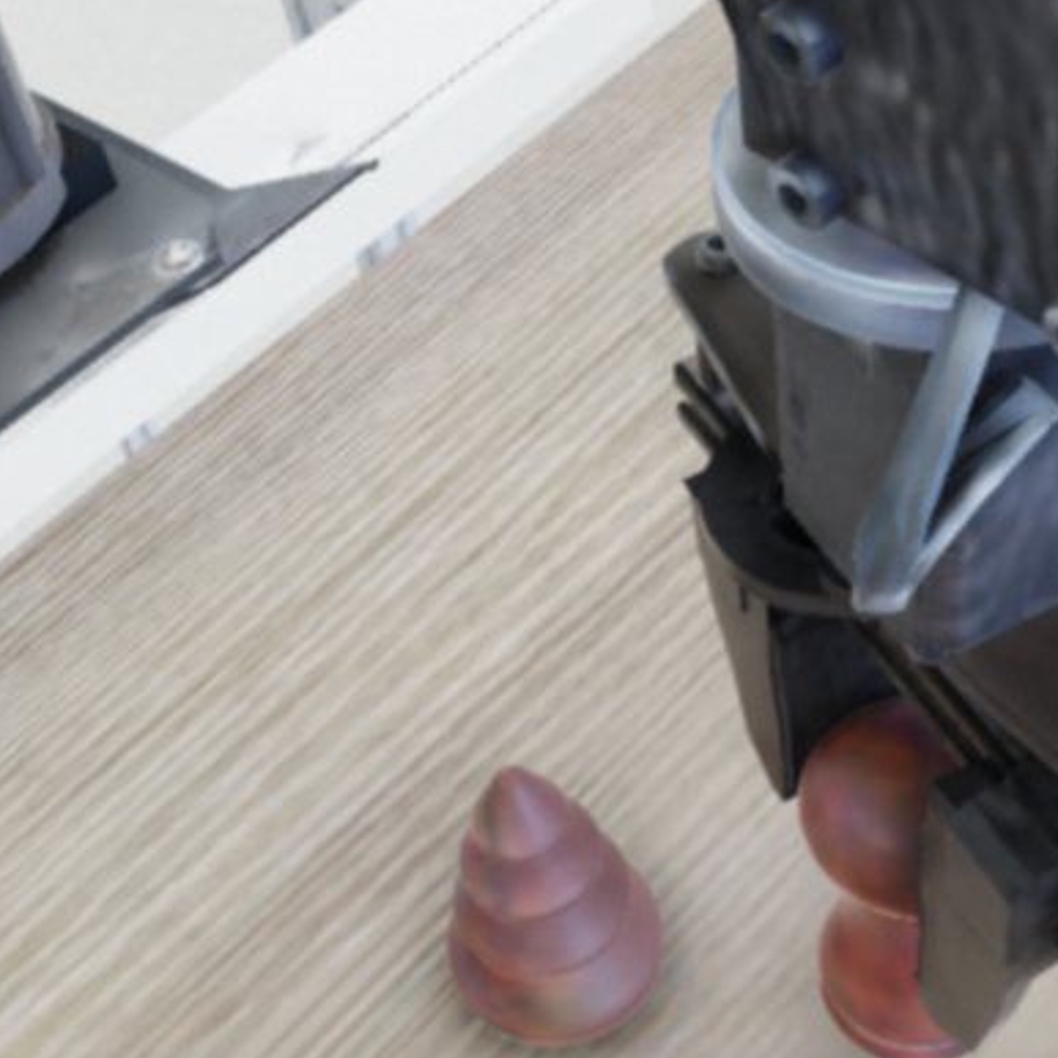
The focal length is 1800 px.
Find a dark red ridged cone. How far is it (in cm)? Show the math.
Position in the image: (555, 886)
Edge pixels: (460, 996), (613, 842)
Apparent size = sqrt((613 - 460)**2 + (996 - 842)**2) = 217 px
Real size ~ 3.4 cm
Depth = focal length * real size / apparent size = 1800 * 3.4 / 217 = 28.2 cm
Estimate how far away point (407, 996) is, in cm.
29.0
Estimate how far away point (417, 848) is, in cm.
30.8
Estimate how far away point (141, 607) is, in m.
0.36
